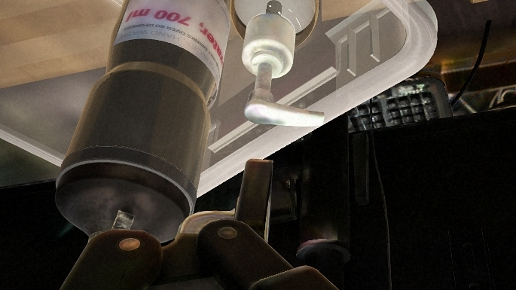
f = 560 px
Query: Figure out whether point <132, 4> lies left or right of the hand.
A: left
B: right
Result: A
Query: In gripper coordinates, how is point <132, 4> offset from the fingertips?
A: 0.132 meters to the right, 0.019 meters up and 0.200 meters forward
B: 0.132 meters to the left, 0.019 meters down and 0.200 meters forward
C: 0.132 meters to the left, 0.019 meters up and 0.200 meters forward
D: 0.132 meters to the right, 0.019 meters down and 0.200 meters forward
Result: C
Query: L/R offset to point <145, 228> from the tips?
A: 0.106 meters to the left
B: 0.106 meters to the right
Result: A
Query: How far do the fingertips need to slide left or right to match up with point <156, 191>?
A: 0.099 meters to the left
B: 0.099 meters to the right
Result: A
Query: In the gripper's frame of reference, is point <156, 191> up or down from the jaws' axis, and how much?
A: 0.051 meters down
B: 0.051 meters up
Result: A
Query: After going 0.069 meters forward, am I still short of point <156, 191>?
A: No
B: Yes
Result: B
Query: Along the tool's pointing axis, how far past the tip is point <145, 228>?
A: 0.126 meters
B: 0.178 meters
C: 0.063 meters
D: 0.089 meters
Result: D
